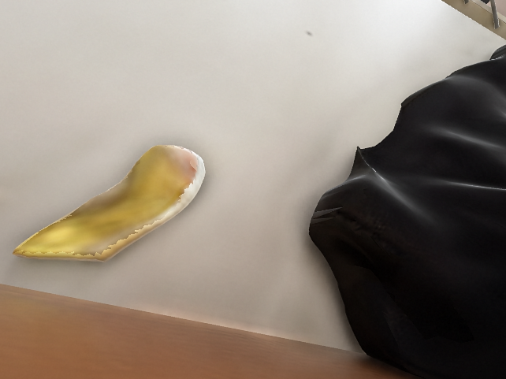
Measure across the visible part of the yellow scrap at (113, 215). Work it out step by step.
Actual size ≈ 1.8 cm
Edge pixels: (98, 194), (133, 242)
Apparent size = √((133 − 98)² + (242 − 194)²) = 59 px
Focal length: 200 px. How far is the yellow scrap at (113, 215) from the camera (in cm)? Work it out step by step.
Distance = focal length × actual size / apparent size = 200 × 1.8 / 59 = 6.1 cm
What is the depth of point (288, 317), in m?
0.07
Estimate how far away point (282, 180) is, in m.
0.09
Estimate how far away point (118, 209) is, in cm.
6.5
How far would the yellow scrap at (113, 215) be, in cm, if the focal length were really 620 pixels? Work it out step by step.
Distance = focal length × actual size / apparent size = 620 × 1.8 / 59 = 18.9 cm
